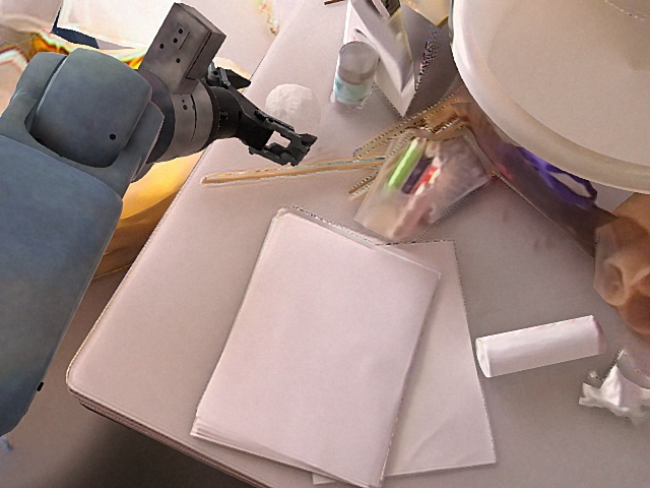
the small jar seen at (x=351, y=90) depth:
0.738m.
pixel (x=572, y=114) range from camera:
0.720m.
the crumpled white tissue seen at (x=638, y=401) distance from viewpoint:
0.647m.
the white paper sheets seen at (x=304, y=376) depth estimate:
0.633m.
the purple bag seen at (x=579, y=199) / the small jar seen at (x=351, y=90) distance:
0.286m.
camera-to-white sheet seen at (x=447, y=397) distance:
0.643m.
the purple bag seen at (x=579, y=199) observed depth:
0.650m.
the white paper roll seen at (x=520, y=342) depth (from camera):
0.644m.
